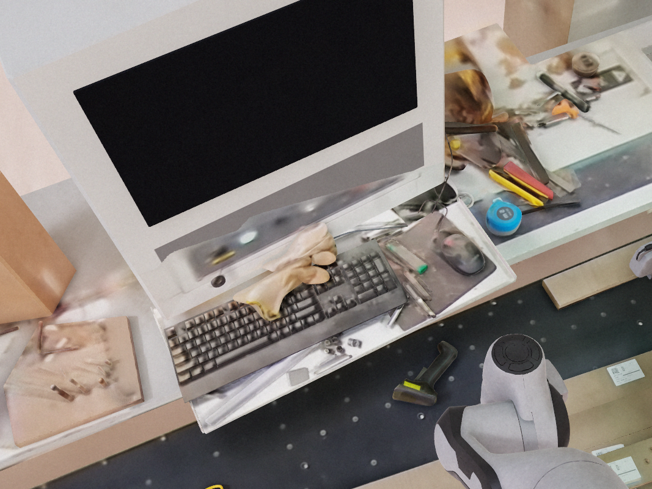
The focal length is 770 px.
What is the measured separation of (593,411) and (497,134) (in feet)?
2.103

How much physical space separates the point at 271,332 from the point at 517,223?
553 millimetres

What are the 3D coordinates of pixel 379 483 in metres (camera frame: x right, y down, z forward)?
(0.101, 0.450, 1.442)

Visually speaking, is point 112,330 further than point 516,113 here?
No

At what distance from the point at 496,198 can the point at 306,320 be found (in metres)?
0.492

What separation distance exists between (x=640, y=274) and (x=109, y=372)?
42.36 inches

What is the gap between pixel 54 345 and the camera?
1548 mm

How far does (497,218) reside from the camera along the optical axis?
155.2 cm

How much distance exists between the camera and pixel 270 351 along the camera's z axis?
1386 millimetres

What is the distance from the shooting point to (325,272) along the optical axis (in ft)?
4.705

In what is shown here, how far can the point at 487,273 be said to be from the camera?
142.3 centimetres

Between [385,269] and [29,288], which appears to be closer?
[385,269]

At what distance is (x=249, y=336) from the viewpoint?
1.400 m

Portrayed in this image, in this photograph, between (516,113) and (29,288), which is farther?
(516,113)

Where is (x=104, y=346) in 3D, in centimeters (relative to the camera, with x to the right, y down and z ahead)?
(-43.9, 20.2, 153.2)

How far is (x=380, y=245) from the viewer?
149.6 centimetres

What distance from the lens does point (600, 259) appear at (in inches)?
64.70
